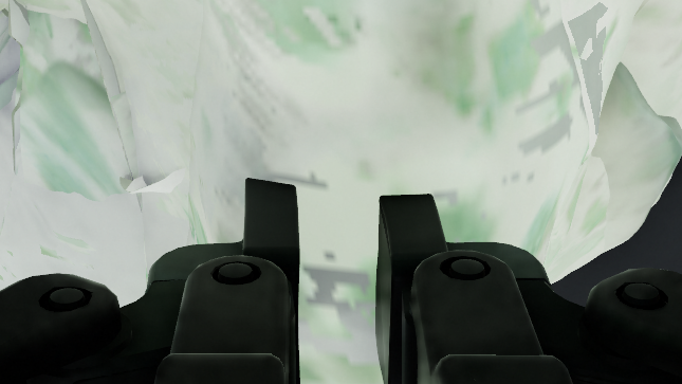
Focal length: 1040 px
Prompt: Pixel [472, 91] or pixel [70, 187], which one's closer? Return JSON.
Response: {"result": "pixel [472, 91]"}

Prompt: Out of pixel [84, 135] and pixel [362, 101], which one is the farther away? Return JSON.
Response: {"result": "pixel [84, 135]"}

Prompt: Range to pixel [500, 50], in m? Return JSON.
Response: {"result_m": 0.141}

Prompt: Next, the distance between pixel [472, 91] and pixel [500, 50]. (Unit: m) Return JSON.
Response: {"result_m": 0.007}

